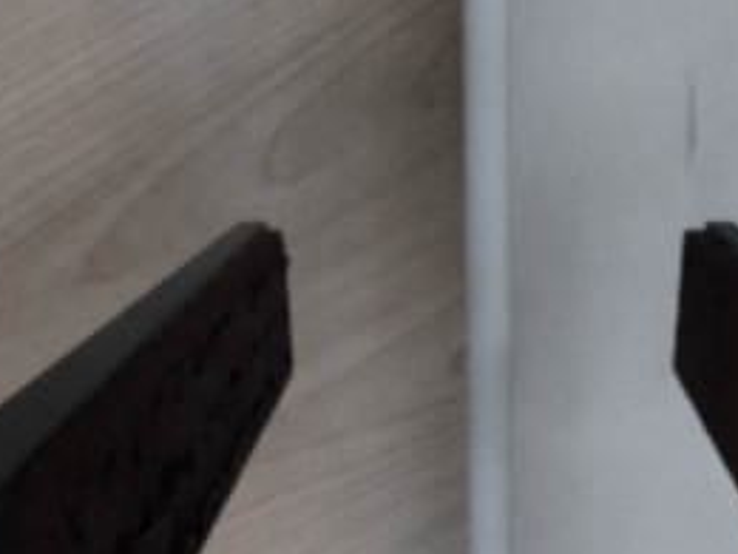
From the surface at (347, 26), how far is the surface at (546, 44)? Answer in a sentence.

The direct distance between the surface at (347, 26) and the surface at (546, 44) works out to 0.049 m.

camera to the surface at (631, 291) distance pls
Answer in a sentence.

From the viewpoint of this photo, the surface at (631, 291) is 0.170 m away.

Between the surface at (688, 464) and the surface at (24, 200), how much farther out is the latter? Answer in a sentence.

How much farther the surface at (24, 200) is than the surface at (688, 464) from the camera: 0.032 m.

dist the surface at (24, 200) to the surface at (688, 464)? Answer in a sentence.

Taking depth into account, the surface at (24, 200) and the surface at (688, 464) are 0.170 m apart.

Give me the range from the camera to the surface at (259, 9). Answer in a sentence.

In camera coordinates, the surface at (259, 9) has a depth of 0.190 m.

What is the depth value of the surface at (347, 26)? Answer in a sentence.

From the viewpoint of this photo, the surface at (347, 26) is 0.187 m away.

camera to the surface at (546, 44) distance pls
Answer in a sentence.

From the lens, the surface at (546, 44) is about 0.170 m away.

